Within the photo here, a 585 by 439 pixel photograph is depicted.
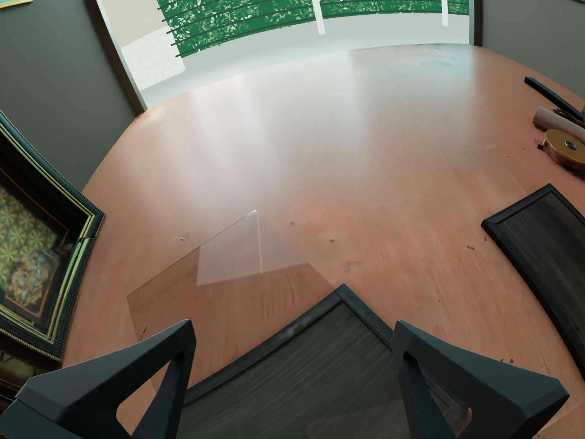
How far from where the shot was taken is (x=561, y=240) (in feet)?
1.034

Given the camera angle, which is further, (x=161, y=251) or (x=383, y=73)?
(x=383, y=73)

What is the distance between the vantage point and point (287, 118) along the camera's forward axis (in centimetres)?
83.3

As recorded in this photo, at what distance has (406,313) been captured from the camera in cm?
34.3

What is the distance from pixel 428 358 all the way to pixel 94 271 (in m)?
0.717

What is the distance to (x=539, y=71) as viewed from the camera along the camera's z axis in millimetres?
889

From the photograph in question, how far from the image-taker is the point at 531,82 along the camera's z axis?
761 millimetres

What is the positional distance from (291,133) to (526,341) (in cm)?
74.0

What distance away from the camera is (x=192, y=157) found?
0.797 m

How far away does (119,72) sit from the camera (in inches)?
47.73

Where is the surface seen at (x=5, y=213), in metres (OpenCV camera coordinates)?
(-0.744, -0.015, 0.406)

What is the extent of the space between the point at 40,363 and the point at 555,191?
1178mm

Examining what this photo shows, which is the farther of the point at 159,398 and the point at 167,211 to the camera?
the point at 167,211

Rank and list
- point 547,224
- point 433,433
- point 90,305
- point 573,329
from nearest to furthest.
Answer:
point 433,433 < point 573,329 < point 547,224 < point 90,305

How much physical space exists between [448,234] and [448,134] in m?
0.354

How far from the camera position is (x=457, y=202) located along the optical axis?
45.5cm

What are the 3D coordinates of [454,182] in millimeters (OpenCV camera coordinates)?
(342, -79, 493)
